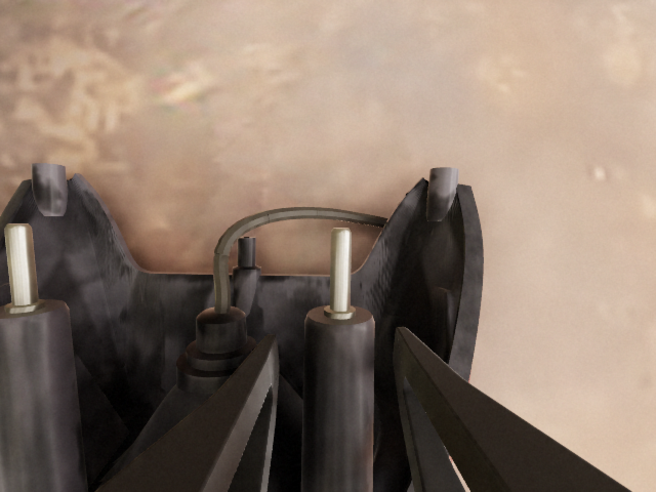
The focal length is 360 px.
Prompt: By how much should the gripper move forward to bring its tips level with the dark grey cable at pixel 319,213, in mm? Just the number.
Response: 68

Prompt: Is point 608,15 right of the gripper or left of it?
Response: right

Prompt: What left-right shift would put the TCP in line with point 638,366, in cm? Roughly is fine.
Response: 16 to the right

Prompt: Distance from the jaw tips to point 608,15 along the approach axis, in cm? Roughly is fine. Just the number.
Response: 19

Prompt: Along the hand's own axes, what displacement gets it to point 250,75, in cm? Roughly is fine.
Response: 5 to the left, 7 up, 16 forward

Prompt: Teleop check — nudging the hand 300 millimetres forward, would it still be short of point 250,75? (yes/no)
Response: No.

